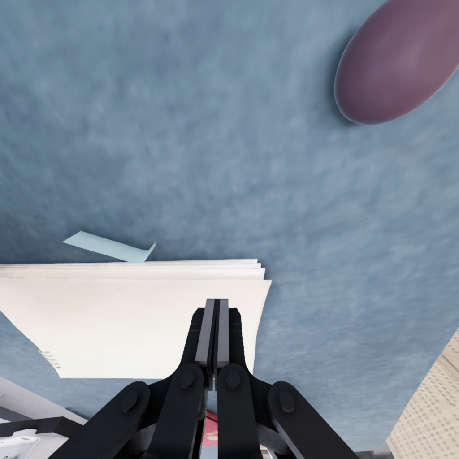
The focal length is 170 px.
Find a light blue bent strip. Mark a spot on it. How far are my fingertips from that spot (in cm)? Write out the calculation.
Where the fingertips would meet: pixel (217, 318), depth ≈ 10.1 cm
Light blue bent strip: pixel (116, 249), depth ≈ 14.5 cm
Ahead = object depth - fingertip depth = 14.5 - 10.1 = 4.4 cm
Right of the fingertips ≈ -9.2 cm
Down from the fingertips ≈ -3.6 cm
Straight-line distance = √(ahead² + right² + down²) = √(4.4² + (-9.2)² + (-3.6)²) = 10.8 cm
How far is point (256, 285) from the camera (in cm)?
16.3
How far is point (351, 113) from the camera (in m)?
0.09
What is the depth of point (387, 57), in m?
0.07
